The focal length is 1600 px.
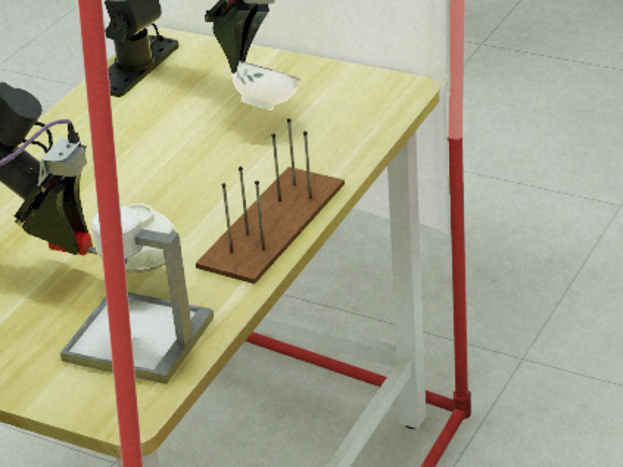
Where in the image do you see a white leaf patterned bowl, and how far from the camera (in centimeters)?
(258, 89), 252.5 centimeters

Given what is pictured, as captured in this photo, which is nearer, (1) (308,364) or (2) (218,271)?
(2) (218,271)

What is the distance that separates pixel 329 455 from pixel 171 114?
0.774 metres

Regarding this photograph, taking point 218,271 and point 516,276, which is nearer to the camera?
point 218,271

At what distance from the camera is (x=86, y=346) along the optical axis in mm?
2173

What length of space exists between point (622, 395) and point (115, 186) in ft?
5.467

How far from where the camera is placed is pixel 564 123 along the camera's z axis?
3.987m

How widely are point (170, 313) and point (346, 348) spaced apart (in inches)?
35.24

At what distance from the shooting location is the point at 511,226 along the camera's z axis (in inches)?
143.23

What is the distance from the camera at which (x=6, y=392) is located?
211.8cm

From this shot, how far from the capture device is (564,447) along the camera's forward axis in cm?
303.1

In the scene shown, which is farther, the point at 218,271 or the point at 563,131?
the point at 563,131

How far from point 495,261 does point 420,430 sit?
0.575 m

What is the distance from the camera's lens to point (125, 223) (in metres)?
2.068

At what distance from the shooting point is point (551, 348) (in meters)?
3.273

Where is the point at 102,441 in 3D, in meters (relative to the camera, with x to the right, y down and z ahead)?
(-0.265, 0.263, 2.027)

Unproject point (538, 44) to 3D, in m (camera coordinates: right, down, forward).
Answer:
(0.613, -0.510, 4.325)

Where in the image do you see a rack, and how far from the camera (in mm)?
[305, 193], 2442 mm

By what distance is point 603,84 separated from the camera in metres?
4.129
